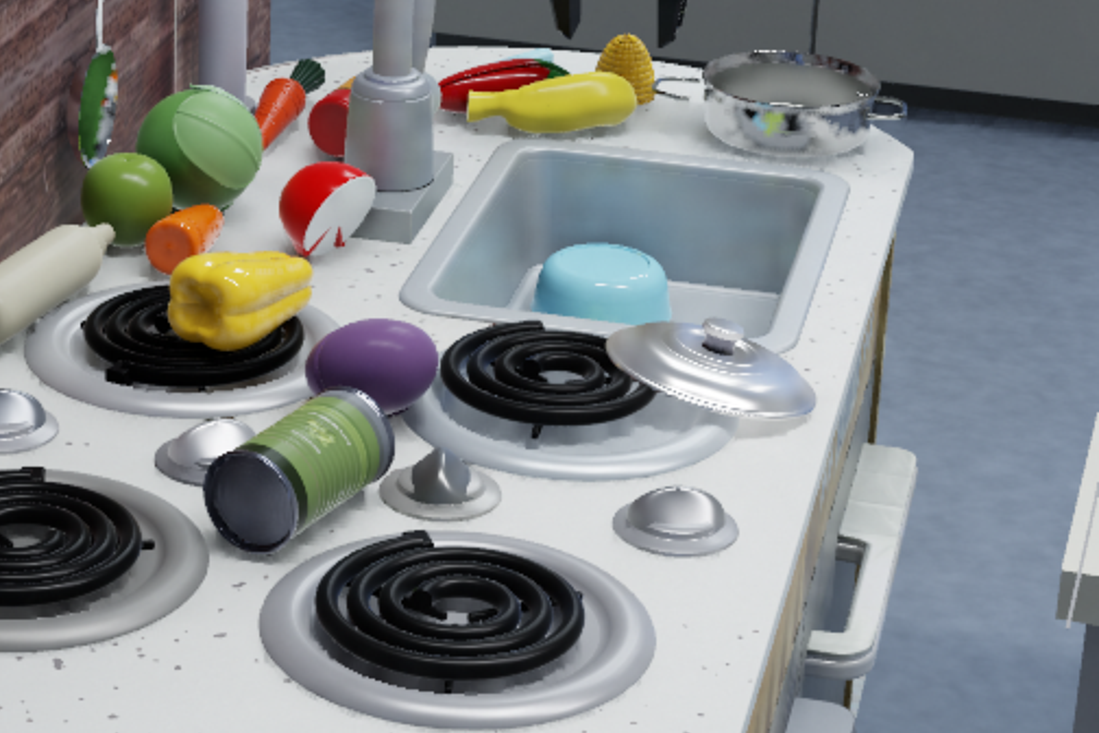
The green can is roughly 4 cm across.
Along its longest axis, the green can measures 9 cm.
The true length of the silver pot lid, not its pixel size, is 10 cm.
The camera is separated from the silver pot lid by 137 cm.
